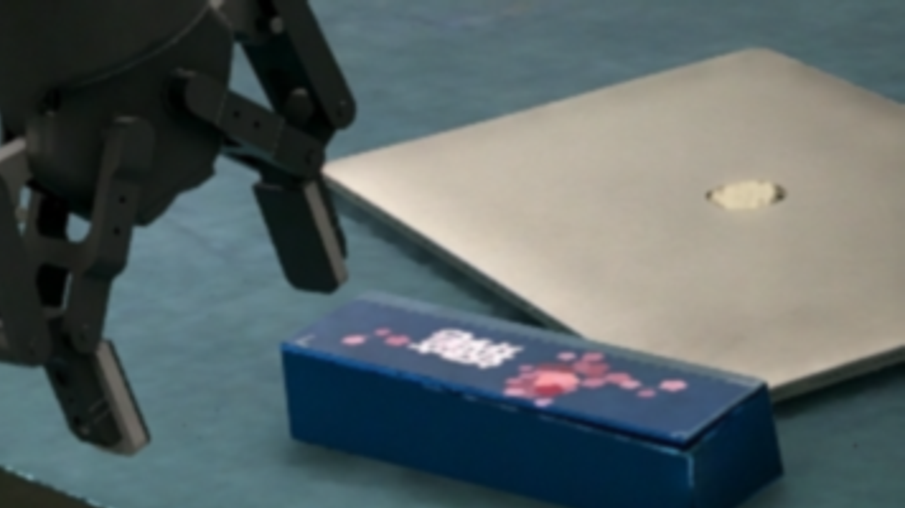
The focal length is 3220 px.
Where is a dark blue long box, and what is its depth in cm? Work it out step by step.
Location: (616, 448)
Edges: (282, 357), (782, 471)
Size in pixels = √((782 - 282)² + (471 - 357)²) = 513 px
True size ≈ 17.1 cm
Depth = focal length × true size / size in pixels = 3220 × 17.1 / 513 = 107.3 cm
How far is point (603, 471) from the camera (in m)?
0.992
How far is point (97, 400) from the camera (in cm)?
93.8
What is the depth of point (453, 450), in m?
1.033
